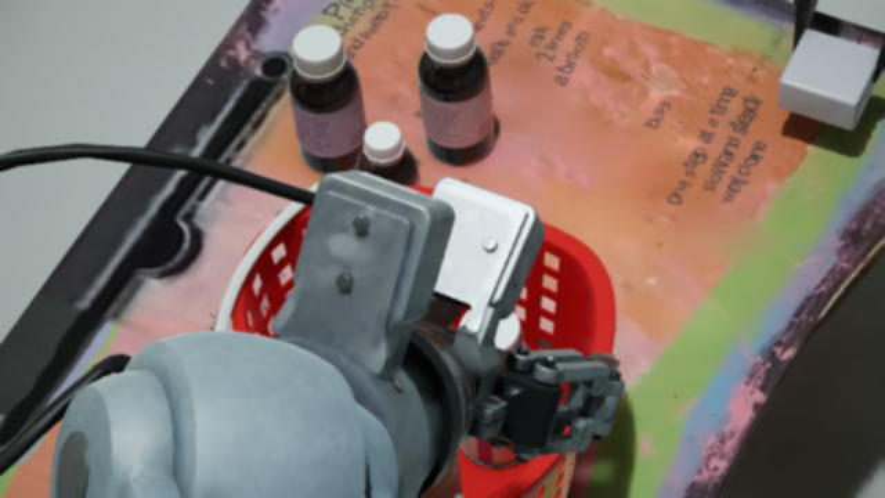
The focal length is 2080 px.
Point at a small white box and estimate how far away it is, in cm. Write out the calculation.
Location: (822, 86)
Opposite edges: (789, 60), (873, 87)
Apparent size = √((873 - 789)² + (87 - 60)²) = 88 px
Actual size ≈ 5.3 cm
Distance from the camera = focal length × actual size / apparent size = 2080 × 5.3 / 88 = 125.3 cm
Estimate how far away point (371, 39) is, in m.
1.32
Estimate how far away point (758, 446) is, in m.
1.43
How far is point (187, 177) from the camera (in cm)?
126.0
